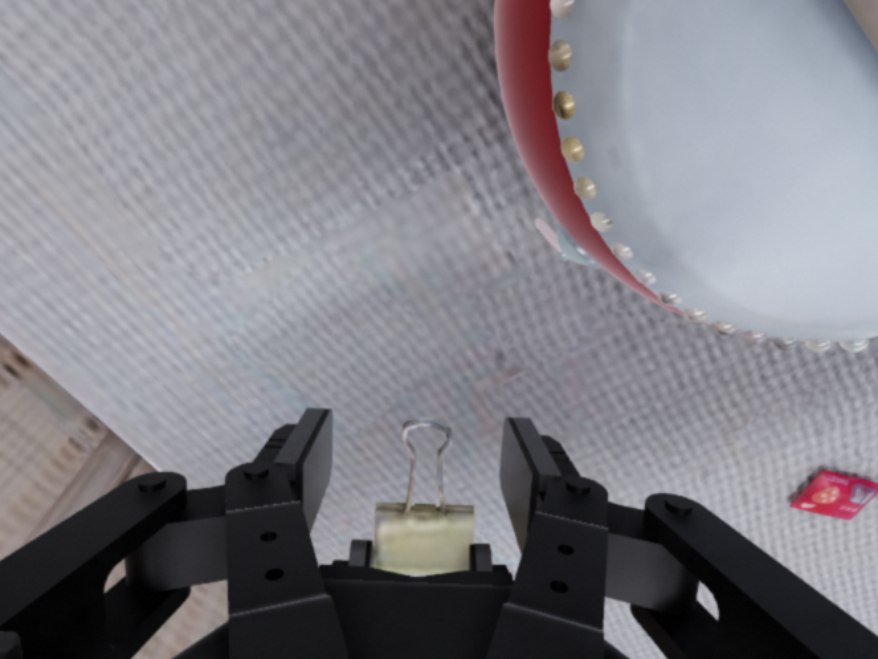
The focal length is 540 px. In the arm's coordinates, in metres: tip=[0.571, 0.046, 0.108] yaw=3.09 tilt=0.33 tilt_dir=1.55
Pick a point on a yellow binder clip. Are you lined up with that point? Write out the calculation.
Yellow binder clip: at (404, 544)
Where the gripper would land: (421, 230)
Offset right in the image ≈ -0.002 m
Offset up in the image ≈ -0.040 m
Image right, in the arm's axes = (cos(yaw), sin(yaw)) = (cos(3.09), sin(3.09)) = (-0.999, 0.052)
Image up, in the arm's axes = (-sin(yaw), cos(yaw)) = (-0.052, -0.999)
Move = offset right * image right + offset up * image up = -0.002 * (-0.999, 0.052) + (-0.040) * (-0.052, -0.999) = (0.004, 0.040) m
New position = tip + move = (0.571, 0.046) + (0.004, 0.040) = (0.575, 0.086) m
Length of the move = sqrt(0.004^2 + 0.040^2) = 0.040 m
Lined up (within 0.02 m)? 0.040 >= 0.02, so no
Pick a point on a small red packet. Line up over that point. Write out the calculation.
Small red packet: at (828, 497)
Where the gripper would land: (421, 230)
Offset right in the image ≈ 0.309 m
Offset up in the image ≈ -0.187 m
Image right, in the arm's axes = (cos(yaw), sin(yaw)) = (cos(3.09), sin(3.09)) = (-0.999, 0.052)
Image up, in the arm's axes = (-sin(yaw), cos(yaw)) = (-0.052, -0.999)
Move = offset right * image right + offset up * image up = 0.309 * (-0.999, 0.052) + (-0.187) * (-0.052, -0.999) = (-0.299, 0.203) m
New position = tip + move = (0.571, 0.046) + (-0.299, 0.203) = (0.272, 0.249) m
Length of the move = sqrt((-0.299)^2 + 0.203^2) = 0.361 m
Lined up before the move (within 0.02 m)? 0.361 >= 0.02, so no
